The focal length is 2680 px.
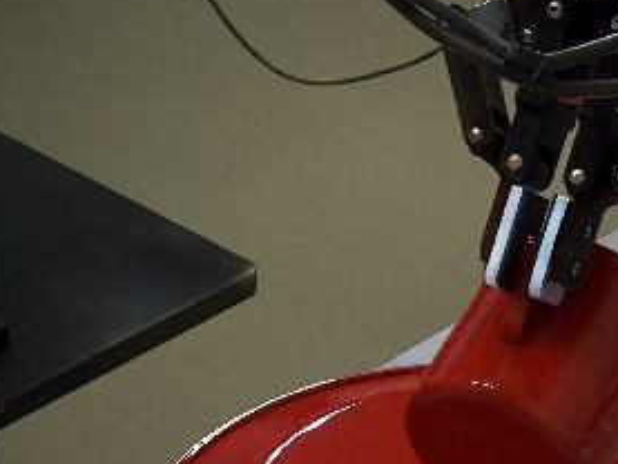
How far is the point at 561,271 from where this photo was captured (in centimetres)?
96.7

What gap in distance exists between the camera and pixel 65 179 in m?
1.525

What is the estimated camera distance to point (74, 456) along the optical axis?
2.767m

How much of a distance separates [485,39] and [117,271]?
623 mm

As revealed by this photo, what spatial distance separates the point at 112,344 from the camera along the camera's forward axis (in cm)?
137.4

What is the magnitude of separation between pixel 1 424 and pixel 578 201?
45.9cm

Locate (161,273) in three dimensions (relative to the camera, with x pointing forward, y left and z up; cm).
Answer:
(143.2, 7.8, -2.2)

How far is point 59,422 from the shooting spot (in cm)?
282.3

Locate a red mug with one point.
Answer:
[498,389]

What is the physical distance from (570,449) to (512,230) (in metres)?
0.082

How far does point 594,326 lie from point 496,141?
0.077 meters

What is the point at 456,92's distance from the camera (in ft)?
3.266

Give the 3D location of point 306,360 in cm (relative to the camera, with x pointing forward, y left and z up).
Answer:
(289.9, 0.2, -13.8)

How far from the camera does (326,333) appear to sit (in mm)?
2943

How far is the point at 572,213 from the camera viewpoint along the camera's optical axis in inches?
38.19
